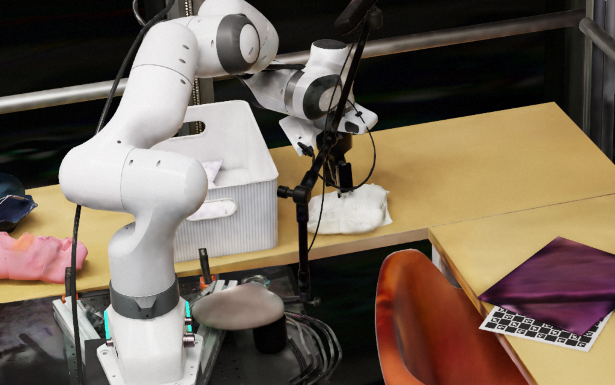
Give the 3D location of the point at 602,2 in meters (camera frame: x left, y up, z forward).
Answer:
(-0.675, 0.436, 4.073)

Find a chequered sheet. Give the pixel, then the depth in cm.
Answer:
(503, 319), 330.0 cm

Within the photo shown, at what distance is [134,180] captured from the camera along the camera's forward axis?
9.543 ft

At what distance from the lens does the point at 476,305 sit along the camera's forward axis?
3.39 m

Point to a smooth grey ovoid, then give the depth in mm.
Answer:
[232, 309], 3171 mm

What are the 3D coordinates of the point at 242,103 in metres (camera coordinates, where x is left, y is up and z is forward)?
(0.140, 0.192, 3.819)

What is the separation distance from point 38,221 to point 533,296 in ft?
3.50

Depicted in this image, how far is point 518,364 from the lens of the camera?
3.20 m

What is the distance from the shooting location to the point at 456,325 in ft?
11.84

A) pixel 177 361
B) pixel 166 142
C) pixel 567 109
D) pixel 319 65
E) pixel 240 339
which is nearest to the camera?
pixel 177 361

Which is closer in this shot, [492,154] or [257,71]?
[257,71]

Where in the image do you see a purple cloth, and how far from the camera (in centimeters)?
[584,299], 333.8 centimeters

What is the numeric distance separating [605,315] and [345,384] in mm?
1241

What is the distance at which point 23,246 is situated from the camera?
3473 millimetres

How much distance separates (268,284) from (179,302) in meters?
0.28

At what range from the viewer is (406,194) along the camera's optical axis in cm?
375.4

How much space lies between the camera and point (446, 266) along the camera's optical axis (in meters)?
3.61

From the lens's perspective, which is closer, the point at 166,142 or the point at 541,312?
the point at 541,312

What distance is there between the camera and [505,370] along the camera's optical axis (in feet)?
12.00

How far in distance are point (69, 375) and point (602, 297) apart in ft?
3.29
